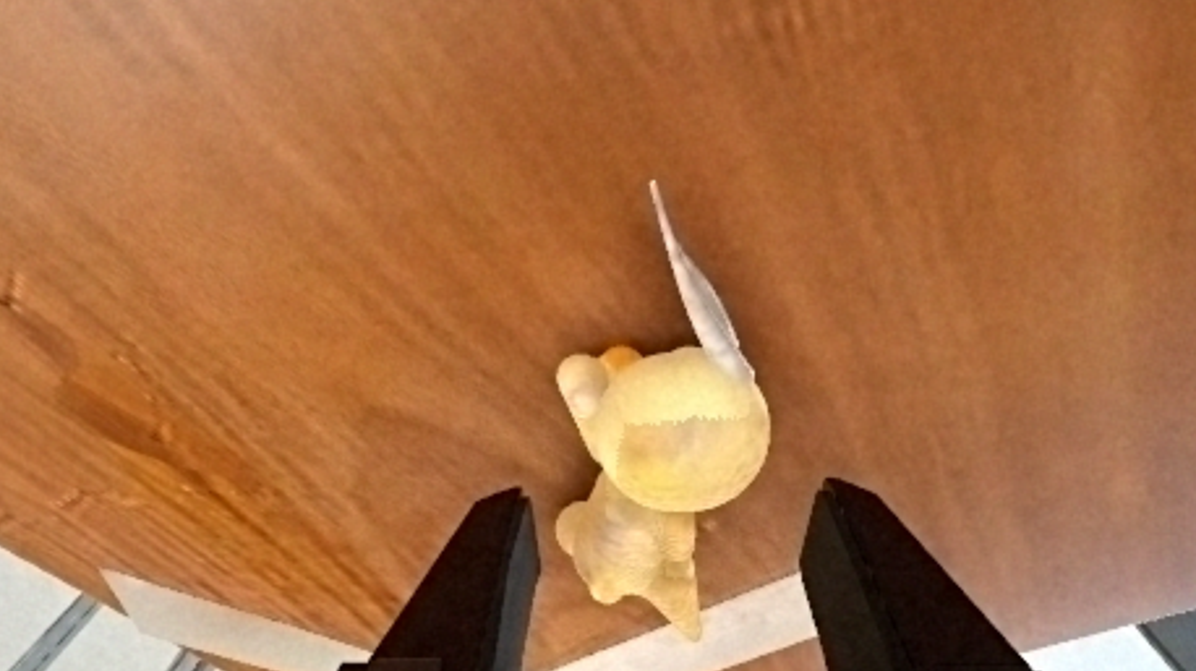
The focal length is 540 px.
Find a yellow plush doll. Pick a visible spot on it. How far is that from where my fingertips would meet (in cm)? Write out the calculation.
Where the fingertips would meet: pixel (672, 519), depth ~ 10.6 cm
Yellow plush doll: pixel (708, 413), depth ~ 8.9 cm
Forward = object depth - fingertip depth = 8.9 - 10.6 = -1.7 cm
Right of the fingertips ~ 0.5 cm
Down from the fingertips ~ -2.2 cm
Distance = sqrt(forward**2 + right**2 + down**2) = sqrt((-1.7)**2 + 0.5**2 + (-2.2)**2) = 2.8 cm
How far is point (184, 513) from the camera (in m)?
0.136
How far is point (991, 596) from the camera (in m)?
0.156
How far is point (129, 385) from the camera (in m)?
0.116
